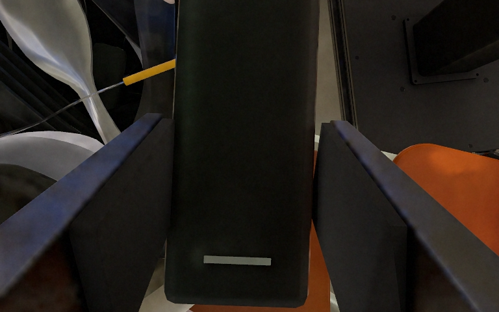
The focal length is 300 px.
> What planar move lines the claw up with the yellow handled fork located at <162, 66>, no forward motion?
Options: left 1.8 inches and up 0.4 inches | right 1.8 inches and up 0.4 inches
left 1.8 inches and up 0.4 inches
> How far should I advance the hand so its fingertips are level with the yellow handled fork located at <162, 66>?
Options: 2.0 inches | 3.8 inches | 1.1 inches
3.8 inches
